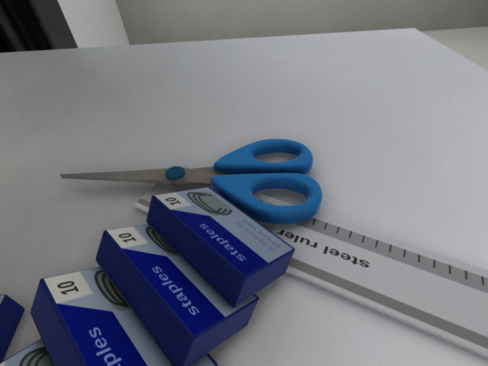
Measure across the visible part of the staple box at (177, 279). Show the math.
True size ≈ 5.1 cm
Endpoints: (138, 225), (223, 342)
Size in pixels = √((223 - 138)² + (342 - 225)²) = 145 px
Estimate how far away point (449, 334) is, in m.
0.093
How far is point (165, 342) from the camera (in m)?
0.077
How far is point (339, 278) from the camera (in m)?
0.108
